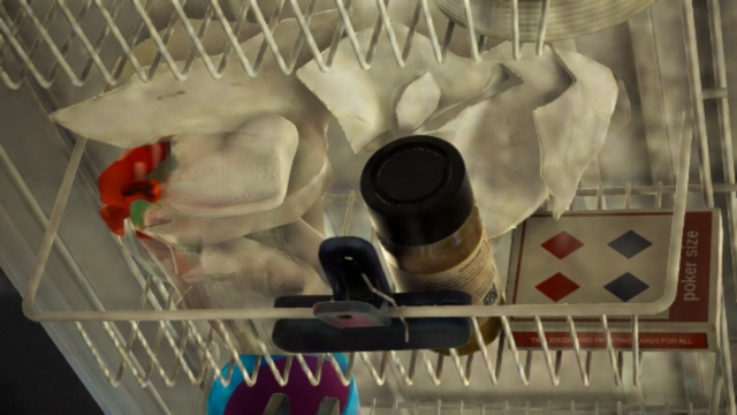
How far is the spot at x=413, y=399 away from the black bag clip @ x=367, y=287, in cm? Just the number. 30.7
What is the distance between the camera and the spot at x=180, y=175, in cm? Just the number. 61.9
Is the distance from the camera to the spot at x=40, y=98 smaller than the distance from the camera to the black bag clip @ x=367, y=287? Return a boolean. false
Which object has the greater depth, the spot at x=706, y=153 or the spot at x=395, y=390? spot at x=395, y=390
What is the distance between the camera and the spot at x=435, y=178, in cm? Just the number. 59.3
